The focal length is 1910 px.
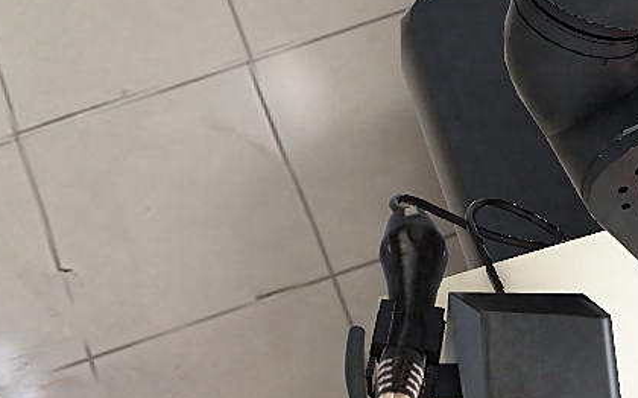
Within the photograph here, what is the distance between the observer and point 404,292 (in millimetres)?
1282

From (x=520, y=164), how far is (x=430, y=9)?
0.675 feet

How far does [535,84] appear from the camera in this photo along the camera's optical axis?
1.05 meters

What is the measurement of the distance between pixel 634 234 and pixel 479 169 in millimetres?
921

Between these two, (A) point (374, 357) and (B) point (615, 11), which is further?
(A) point (374, 357)

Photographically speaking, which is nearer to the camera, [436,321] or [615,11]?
[615,11]

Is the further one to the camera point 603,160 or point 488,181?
point 488,181

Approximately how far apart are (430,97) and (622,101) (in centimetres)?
100.5

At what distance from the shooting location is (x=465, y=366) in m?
1.24

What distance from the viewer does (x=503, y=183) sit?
78.71 inches

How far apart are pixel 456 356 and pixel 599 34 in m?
0.32

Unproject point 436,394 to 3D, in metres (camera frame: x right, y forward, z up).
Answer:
(0.078, 1.261, -0.129)

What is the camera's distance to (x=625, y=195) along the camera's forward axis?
1.06 meters

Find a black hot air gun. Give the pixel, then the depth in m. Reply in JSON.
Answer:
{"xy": [406, 257], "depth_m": 1.305}

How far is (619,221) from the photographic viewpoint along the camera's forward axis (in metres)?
1.08

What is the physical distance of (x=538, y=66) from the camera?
1.04m

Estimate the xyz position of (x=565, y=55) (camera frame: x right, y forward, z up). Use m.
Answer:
(0.133, 1.031, 0.077)

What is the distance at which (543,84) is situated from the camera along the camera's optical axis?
1.05m
